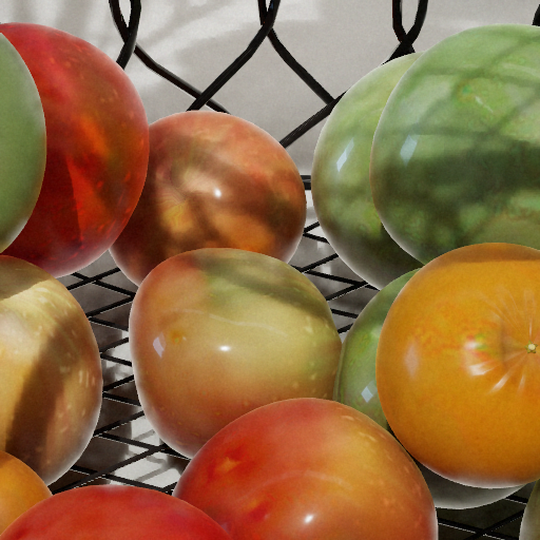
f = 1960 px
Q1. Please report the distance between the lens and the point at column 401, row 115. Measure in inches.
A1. Roughly 19 inches

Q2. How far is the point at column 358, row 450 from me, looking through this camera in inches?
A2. Roughly 18 inches

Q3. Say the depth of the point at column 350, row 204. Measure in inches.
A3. Roughly 22 inches

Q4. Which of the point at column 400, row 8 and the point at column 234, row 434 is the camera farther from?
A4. The point at column 400, row 8

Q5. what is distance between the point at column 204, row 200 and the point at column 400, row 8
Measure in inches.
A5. Roughly 4 inches

